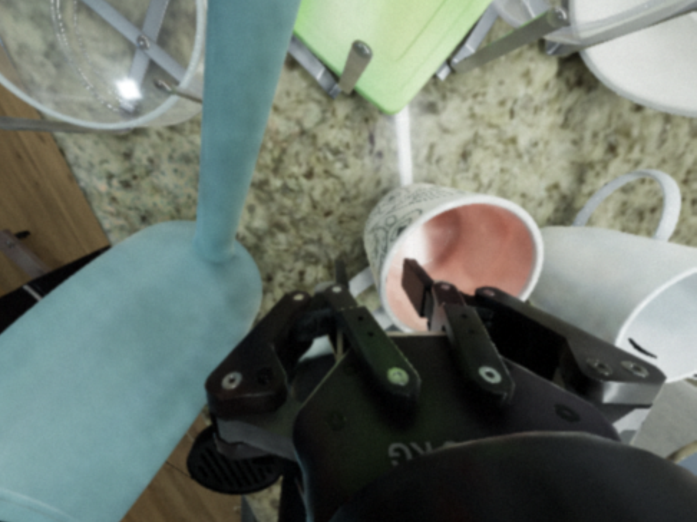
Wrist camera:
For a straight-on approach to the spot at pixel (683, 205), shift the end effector 32.3 centimetres to the right and 2.7 centimetres up.
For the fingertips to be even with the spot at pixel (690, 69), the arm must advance 3.9 centimetres.
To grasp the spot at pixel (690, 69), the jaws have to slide right.
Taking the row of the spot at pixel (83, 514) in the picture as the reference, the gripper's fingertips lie above it.
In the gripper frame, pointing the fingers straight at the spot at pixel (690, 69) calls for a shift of 21.3 centimetres to the right and 12.9 centimetres up.
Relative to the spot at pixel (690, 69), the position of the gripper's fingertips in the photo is lower.
